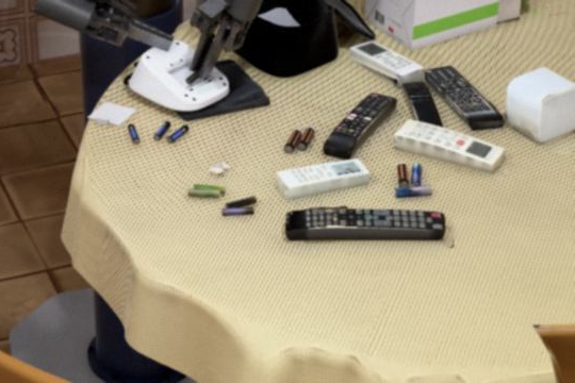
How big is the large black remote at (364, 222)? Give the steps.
Real size ≈ 21.0 cm
Opposite edges: (285, 223), (444, 222)
Apparent size = √((444 - 285)² + (223 - 222)²) = 159 px
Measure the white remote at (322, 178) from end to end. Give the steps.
Real size ≈ 12.7 cm
Opposite edges: (278, 186), (368, 170)
Apparent size = √((368 - 278)² + (186 - 170)²) = 91 px
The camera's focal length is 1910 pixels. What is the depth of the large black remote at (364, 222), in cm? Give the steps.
Depth = focal length · real size / apparent size = 1910 · 21.0 / 159 = 252.3 cm
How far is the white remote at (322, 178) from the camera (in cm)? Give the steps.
Depth = focal length · real size / apparent size = 1910 · 12.7 / 91 = 266.6 cm
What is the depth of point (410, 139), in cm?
268.3
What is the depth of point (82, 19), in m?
2.77
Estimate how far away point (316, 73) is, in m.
2.90
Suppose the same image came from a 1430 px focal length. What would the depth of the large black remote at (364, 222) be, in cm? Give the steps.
Depth = focal length · real size / apparent size = 1430 · 21.0 / 159 = 188.9 cm
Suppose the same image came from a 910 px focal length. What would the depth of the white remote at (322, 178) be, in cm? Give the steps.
Depth = focal length · real size / apparent size = 910 · 12.7 / 91 = 127.0 cm
